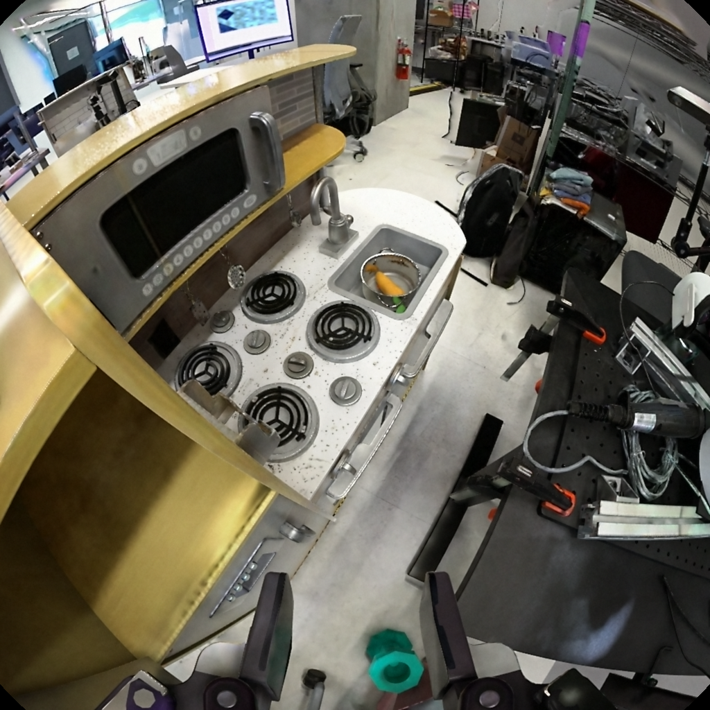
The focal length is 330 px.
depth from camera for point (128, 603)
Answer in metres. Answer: 0.219
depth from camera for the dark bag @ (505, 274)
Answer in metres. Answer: 1.360
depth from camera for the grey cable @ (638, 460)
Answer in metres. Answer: 0.301
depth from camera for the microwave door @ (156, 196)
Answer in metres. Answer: 0.277
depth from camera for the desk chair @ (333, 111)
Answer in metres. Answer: 1.434
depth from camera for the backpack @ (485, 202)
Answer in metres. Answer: 1.295
